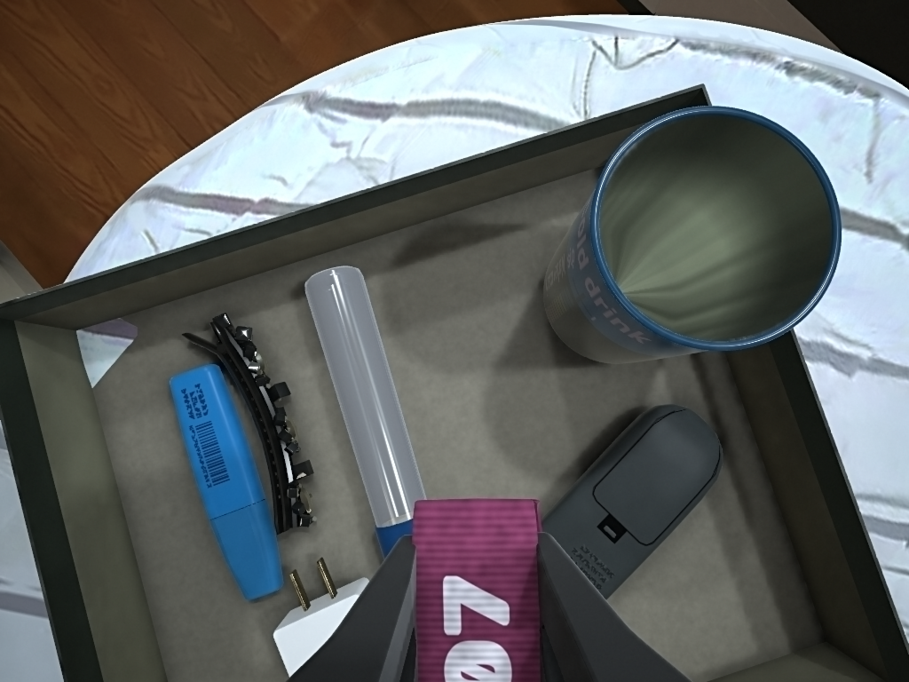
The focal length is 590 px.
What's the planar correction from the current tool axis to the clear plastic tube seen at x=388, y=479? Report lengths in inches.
In the gripper frame, pointing the fingers straight at the clear plastic tube seen at x=388, y=479 calls for a shift of 1.2 in left and 2.8 in down.
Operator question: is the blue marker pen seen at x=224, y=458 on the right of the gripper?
Nope.
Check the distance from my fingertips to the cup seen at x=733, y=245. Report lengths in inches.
The cup seen at x=733, y=245 is 6.5 in away.
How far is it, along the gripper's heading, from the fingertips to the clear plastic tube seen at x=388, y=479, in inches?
It's 4.6 in.
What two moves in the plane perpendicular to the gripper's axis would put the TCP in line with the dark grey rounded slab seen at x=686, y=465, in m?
The alignment correction needed for the dark grey rounded slab seen at x=686, y=465 in the gripper frame is 0.093 m right and 0.069 m down.
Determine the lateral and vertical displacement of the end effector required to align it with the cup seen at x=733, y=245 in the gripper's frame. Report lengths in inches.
Move the gripper 3.8 in right and 0.9 in up.
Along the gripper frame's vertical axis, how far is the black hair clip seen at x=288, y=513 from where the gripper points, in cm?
The TCP, moving up or down in the tool frame to center on the black hair clip seen at x=288, y=513, needs to go 9.3 cm down.
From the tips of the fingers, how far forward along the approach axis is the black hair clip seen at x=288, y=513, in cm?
Around 12.1 cm forward.
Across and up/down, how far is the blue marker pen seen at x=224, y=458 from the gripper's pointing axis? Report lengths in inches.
To line the gripper up with the blue marker pen seen at x=224, y=458 in its own frame, it should move 4.1 in left and 2.8 in down.
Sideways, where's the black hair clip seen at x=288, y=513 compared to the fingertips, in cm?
Should be 7.6 cm left.
